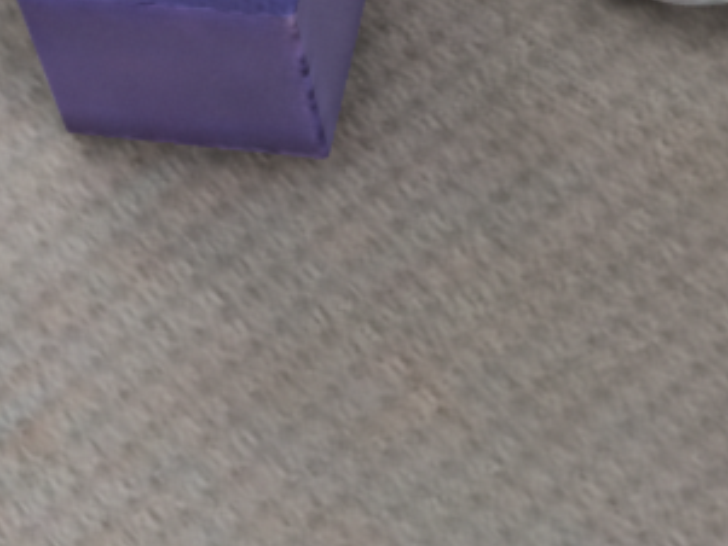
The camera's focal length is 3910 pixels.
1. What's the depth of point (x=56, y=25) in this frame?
92.0 centimetres or so.
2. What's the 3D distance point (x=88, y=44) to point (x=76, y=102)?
About 3.2 centimetres apart.
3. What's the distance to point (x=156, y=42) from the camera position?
The camera is 91.9 centimetres from point (x=156, y=42).
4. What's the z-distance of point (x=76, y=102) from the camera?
Estimated at 95.6 centimetres.
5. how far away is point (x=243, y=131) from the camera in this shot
Approximately 95.5 centimetres.
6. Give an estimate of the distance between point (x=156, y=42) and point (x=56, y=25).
Just about 2.4 centimetres.
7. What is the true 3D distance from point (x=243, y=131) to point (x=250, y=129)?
I get 0.3 centimetres.
